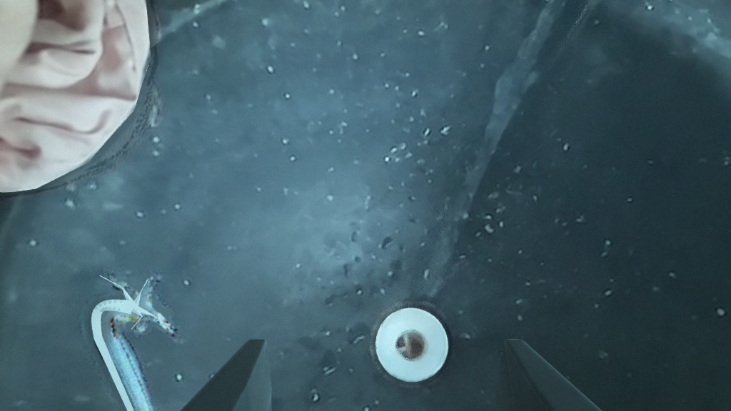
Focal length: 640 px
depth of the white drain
It's roughly 20.7 inches from the lens.
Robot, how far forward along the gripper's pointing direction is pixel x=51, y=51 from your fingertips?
It's 9.0 inches.
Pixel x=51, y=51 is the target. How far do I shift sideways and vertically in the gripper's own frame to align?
You'd move 6.2 inches left and 0.6 inches down.
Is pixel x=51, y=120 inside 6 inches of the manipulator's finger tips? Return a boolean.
false
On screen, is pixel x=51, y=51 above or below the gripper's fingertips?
In the picture, pixel x=51, y=51 is above the gripper's fingertips.
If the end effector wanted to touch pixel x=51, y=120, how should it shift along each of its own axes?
Move 6.0 inches left, 1.6 inches down and 8.0 inches forward.
